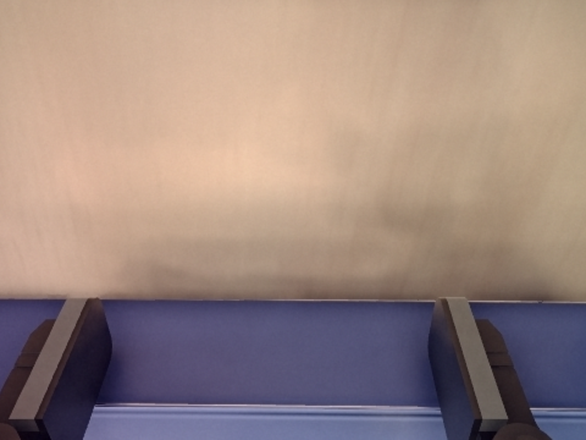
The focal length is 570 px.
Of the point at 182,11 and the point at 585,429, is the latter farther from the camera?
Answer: Yes
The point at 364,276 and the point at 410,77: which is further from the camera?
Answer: The point at 364,276
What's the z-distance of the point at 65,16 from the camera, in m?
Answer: 0.120 m
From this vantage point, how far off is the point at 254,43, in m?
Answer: 0.122 m
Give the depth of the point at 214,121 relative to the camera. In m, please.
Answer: 0.134 m
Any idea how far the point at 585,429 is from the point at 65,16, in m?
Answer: 0.156 m
